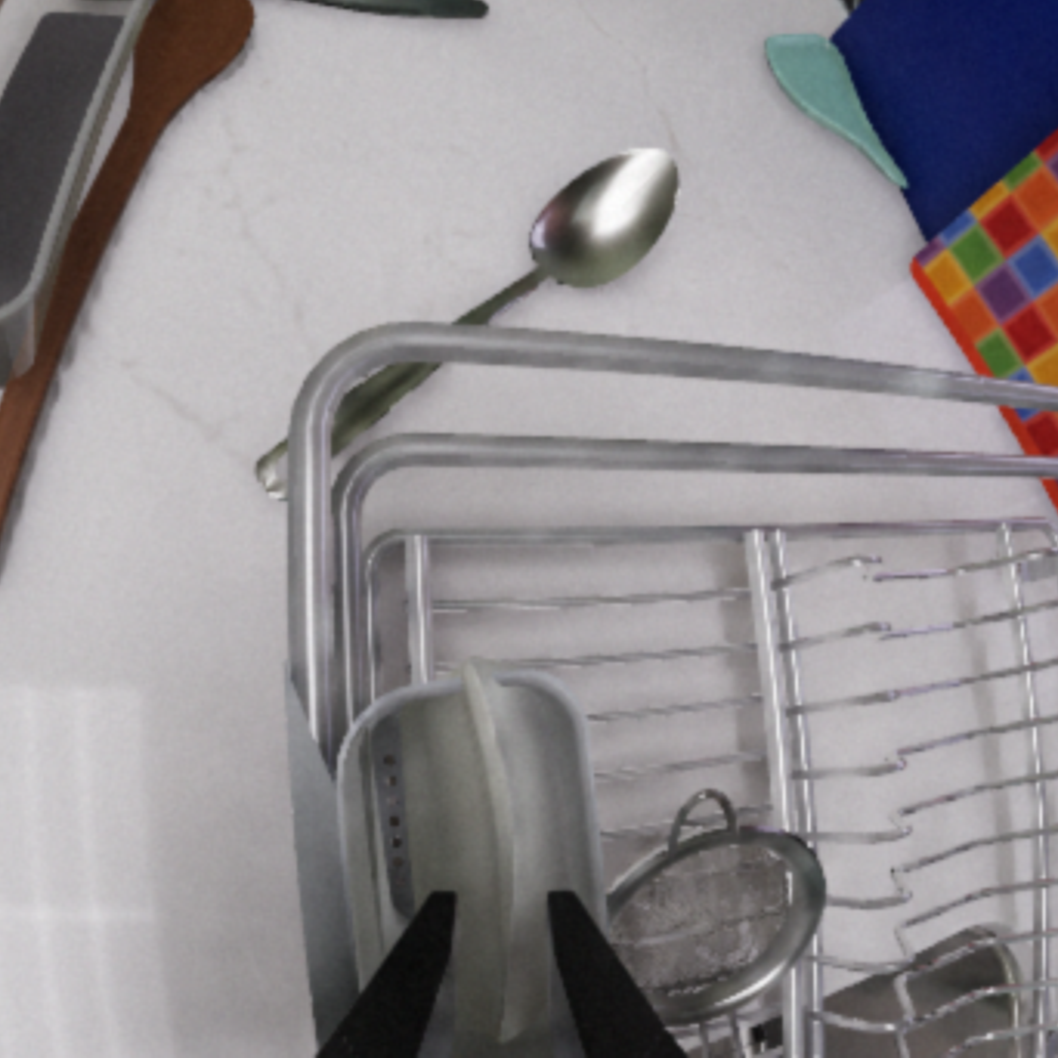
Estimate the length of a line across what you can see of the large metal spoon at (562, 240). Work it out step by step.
Physical size: about 4.4 cm
Endpoints: (538, 216), (606, 284)
Size in pixels = sqrt((606 - 538)^2 + (284 - 216)^2) = 96 px
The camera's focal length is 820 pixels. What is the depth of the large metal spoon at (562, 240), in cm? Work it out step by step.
Distance = focal length * physical size / size in pixels = 820 * 4.4 / 96 = 37.6 cm
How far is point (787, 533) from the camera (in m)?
0.295
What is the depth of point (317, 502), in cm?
14.8
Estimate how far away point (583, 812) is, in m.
0.137
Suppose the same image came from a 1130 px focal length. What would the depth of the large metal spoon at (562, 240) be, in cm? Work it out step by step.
Distance = focal length * physical size / size in pixels = 1130 * 4.4 / 96 = 51.8 cm
